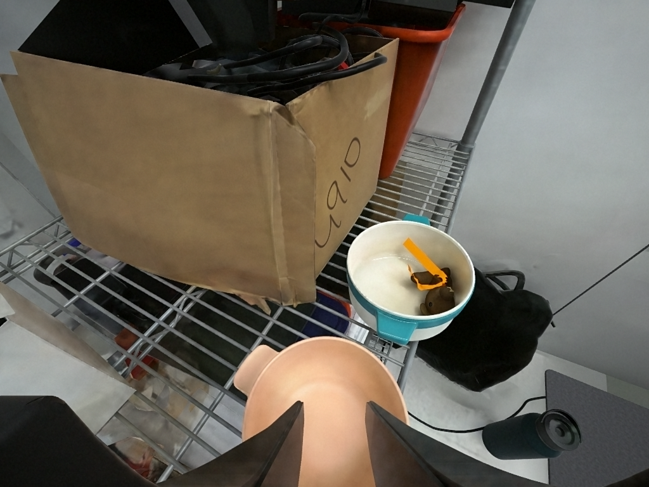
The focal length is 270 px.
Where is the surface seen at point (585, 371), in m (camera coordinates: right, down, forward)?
(0.922, 0.450, 0.952)

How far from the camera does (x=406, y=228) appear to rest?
32.0 cm

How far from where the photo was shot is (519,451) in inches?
26.65

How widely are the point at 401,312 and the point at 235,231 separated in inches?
7.66

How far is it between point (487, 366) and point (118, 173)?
983 mm

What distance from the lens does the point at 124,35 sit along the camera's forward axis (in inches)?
7.71

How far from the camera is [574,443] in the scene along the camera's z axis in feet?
1.890

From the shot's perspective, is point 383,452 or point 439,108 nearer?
point 383,452

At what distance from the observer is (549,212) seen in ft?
2.107

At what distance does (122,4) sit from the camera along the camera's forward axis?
0.576ft

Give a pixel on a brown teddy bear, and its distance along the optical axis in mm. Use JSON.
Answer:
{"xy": [444, 294], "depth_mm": 280}

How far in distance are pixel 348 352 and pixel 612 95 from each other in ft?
2.071

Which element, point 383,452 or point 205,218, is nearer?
point 383,452

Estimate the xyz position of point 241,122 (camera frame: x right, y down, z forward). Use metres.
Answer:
(-0.057, -0.083, 0.186)

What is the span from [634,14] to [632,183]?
0.994ft

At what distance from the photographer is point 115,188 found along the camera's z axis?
0.286 m

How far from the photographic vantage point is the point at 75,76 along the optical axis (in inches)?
9.38

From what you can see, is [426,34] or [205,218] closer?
[205,218]
